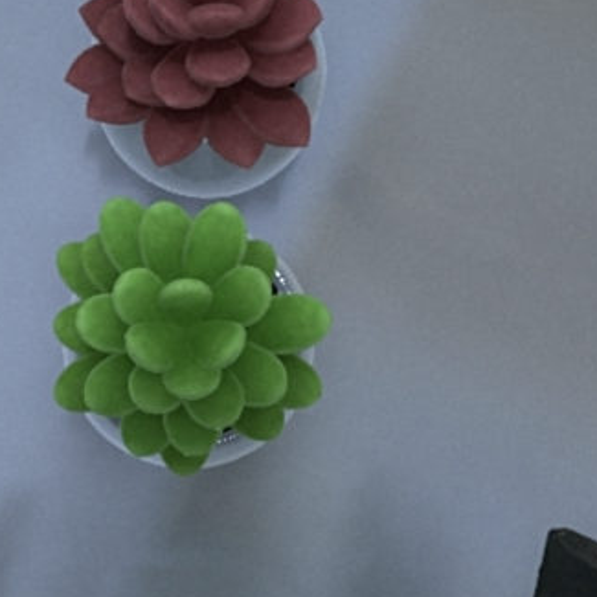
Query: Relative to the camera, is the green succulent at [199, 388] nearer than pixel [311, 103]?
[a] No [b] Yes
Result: [b]
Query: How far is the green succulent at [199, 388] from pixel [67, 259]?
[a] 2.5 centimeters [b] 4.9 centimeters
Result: [b]
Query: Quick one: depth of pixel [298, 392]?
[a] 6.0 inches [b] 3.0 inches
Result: [a]
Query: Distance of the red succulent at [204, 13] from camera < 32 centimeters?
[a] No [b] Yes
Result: [b]
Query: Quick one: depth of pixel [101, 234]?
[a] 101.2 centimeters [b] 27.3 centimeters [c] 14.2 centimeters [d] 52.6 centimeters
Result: [c]
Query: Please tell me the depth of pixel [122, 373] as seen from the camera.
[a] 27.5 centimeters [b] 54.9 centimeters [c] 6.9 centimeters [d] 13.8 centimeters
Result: [d]
